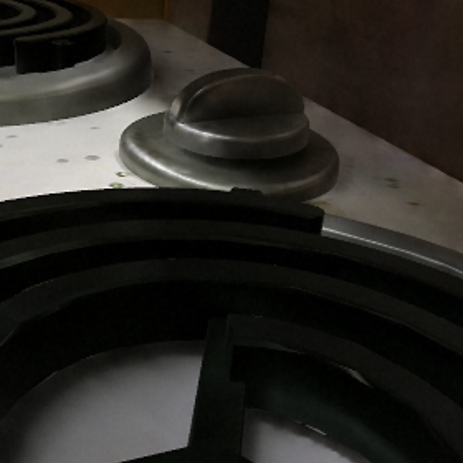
Query: What's the biggest dimension of the hob knob at [217, 98] in centimeters? Roughly is fine.
Result: Approx. 3 centimeters
Query: I'd like the distance from the camera to the hob knob at [217, 98]. In centimeters, please. Roughly is fine.
Result: Approx. 16 centimeters
